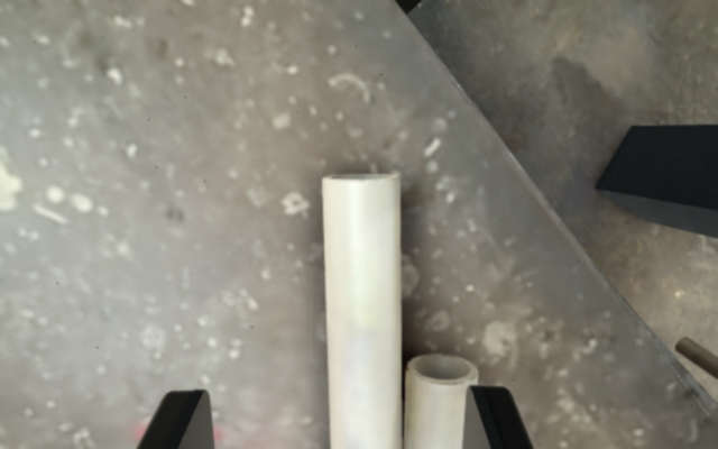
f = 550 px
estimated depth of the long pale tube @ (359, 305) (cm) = 15.0
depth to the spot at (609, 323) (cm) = 18.9
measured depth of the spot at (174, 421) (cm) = 8.5
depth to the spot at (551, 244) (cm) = 18.0
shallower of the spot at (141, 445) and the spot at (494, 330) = spot at (141, 445)
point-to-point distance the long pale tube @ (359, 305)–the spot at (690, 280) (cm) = 113.2
